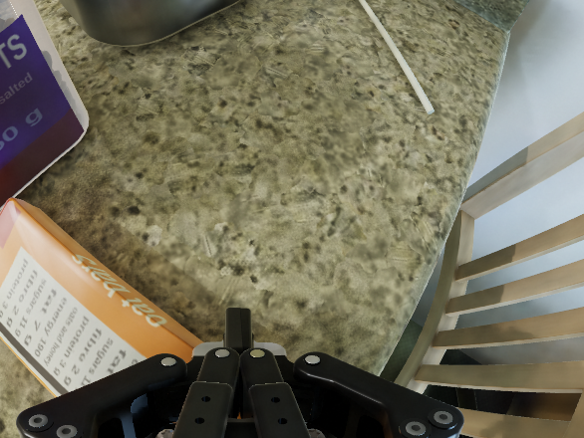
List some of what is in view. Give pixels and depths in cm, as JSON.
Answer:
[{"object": "chopstick", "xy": [417, 86], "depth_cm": 27.4}]

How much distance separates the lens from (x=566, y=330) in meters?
0.253

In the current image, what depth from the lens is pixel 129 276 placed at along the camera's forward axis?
20.3 centimetres

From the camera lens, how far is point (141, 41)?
253mm

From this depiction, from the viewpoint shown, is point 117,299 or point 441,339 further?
point 441,339

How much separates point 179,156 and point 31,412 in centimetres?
17.8

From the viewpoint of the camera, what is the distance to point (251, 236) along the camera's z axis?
0.726 feet

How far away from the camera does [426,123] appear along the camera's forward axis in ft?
0.881

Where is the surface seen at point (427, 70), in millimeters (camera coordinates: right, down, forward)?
(112, -117, 290)

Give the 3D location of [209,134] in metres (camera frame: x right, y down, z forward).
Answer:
(-0.052, -0.054, 0.242)

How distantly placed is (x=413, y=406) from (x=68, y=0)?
0.331 meters

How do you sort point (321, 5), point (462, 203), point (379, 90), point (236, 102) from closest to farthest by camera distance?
point (236, 102) < point (379, 90) < point (321, 5) < point (462, 203)

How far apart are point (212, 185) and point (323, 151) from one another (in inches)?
2.89

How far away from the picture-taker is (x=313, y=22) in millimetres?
294

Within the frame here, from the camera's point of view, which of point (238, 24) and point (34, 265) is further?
point (238, 24)

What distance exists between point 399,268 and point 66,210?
0.665ft

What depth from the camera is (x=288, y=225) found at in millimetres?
227

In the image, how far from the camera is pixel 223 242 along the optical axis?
0.218m
